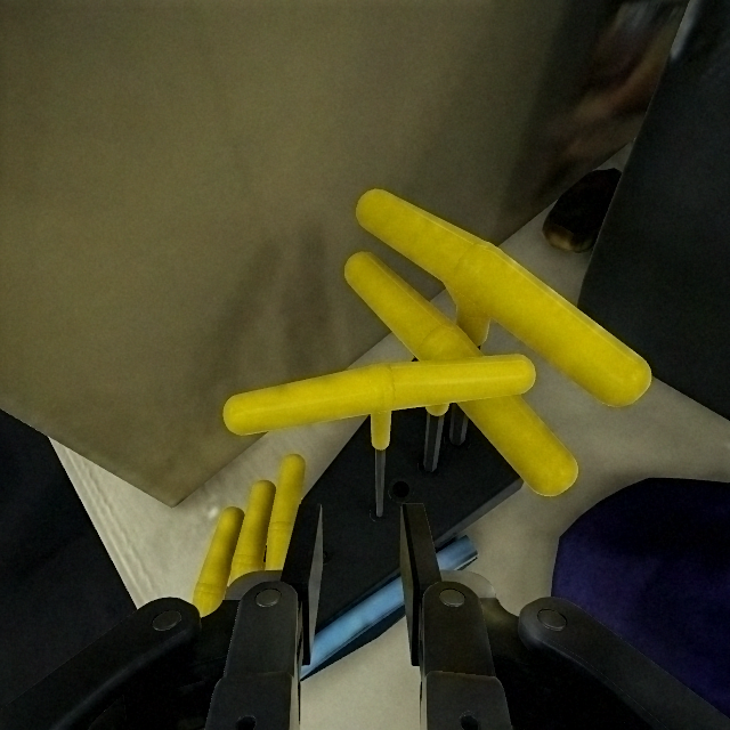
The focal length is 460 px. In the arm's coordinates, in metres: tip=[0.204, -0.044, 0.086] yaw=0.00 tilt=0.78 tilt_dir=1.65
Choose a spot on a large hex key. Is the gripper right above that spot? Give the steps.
Large hex key: pixel (610, 374)
Going straight down, the gripper lands at: (384, 592)
Error right in the image: about 0.076 m
Error up in the image: about 0.038 m
Image right, in the arm's axes = (cos(yaw), sin(yaw)) = (cos(0.00), sin(0.00)) = (1.000, 0.000)
Image up, in the arm's axes = (-sin(yaw), cos(yaw)) = (0.000, 1.000)
Move = error right * image right + error up * image up = 0.076 * (1.000, 0.000) + 0.038 * (0.000, 1.000) = (0.076, 0.038) m
Goal = tip + move = (0.204, -0.044) + (0.076, 0.038) = (0.280, -0.006) m
Distance to move = sqrt(0.076^2 + 0.038^2) = 0.085 m
Lined up (within 0.02 m)? 0.085 >= 0.02, so no
